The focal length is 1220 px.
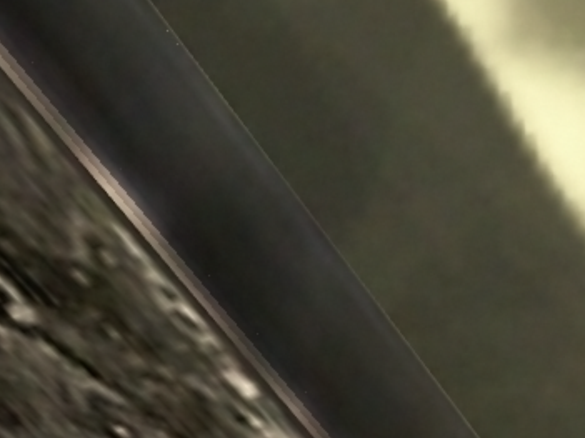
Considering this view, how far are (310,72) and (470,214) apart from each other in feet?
0.239

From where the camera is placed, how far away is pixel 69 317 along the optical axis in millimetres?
225

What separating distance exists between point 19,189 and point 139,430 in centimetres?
6.1

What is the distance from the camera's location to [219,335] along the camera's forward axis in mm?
218

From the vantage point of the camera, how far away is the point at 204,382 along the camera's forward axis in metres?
0.228

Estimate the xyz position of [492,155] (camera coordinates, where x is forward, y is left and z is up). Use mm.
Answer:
(389, -63, 20)

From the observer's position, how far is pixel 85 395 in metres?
0.239

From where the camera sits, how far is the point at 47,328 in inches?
8.98

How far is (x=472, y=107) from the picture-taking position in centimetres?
37.9

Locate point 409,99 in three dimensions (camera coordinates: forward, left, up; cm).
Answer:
(38.2, -3.6, 3.7)

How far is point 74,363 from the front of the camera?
0.233m

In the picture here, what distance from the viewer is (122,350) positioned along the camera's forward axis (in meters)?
0.227

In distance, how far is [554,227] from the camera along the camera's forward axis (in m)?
0.401

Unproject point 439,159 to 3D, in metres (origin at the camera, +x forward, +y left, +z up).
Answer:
(0.394, -0.047, 0.019)
